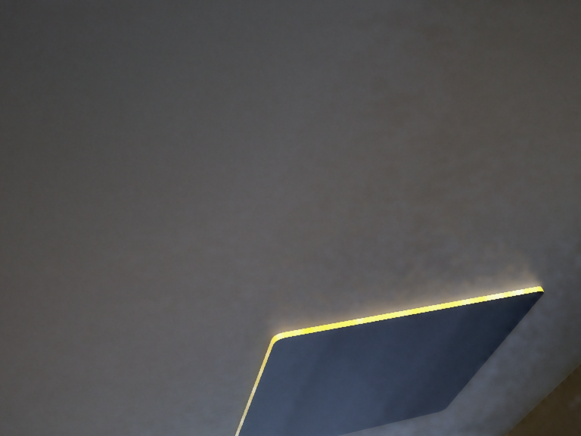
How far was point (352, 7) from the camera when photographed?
0.519ft

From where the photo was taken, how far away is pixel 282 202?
0.207 meters

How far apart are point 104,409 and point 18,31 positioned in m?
0.171

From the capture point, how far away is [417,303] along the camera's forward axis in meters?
0.284

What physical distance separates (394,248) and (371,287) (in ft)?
0.073

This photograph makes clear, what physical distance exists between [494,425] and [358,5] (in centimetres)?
35.3

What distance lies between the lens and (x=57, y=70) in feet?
0.489

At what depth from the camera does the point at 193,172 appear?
18.5 cm

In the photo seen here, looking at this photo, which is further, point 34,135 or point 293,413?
point 293,413

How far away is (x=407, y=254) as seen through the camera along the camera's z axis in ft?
0.824

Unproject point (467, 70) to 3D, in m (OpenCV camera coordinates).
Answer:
(0.042, -0.035, 0.185)

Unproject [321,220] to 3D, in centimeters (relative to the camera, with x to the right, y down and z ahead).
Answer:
(0.9, 0.1, 21.9)

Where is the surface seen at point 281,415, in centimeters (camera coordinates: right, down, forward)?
(-0.4, 8.3, 32.8)

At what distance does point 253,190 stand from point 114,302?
0.183 feet

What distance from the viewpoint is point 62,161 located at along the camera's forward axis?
16.9 centimetres

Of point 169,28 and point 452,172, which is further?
point 452,172

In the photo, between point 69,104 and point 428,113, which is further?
point 428,113

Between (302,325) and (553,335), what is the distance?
0.482 ft

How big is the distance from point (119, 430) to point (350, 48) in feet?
0.619

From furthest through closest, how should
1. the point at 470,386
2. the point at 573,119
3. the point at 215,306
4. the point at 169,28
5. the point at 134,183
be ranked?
the point at 470,386 → the point at 215,306 → the point at 573,119 → the point at 134,183 → the point at 169,28

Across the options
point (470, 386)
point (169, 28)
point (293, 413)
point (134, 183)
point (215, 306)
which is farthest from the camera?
point (470, 386)

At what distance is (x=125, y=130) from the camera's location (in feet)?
0.549

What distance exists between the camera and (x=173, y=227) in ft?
0.660
